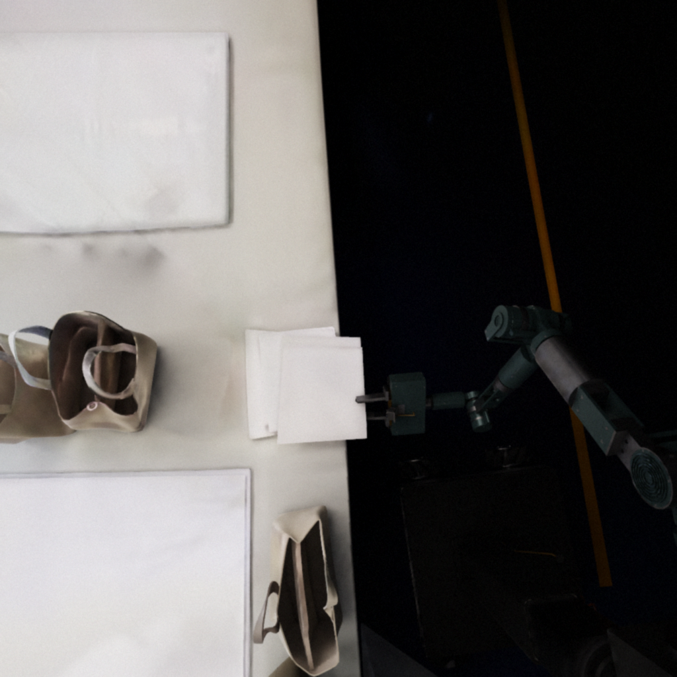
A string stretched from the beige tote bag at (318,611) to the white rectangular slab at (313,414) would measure 18 inches.
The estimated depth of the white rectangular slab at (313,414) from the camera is 44 inches.
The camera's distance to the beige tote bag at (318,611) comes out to 43 inches.
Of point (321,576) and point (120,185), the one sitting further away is point (120,185).
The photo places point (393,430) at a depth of 45 inches.
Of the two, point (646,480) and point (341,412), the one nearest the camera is point (646,480).
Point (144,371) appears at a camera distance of 41 inches.
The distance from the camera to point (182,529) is 44 inches.
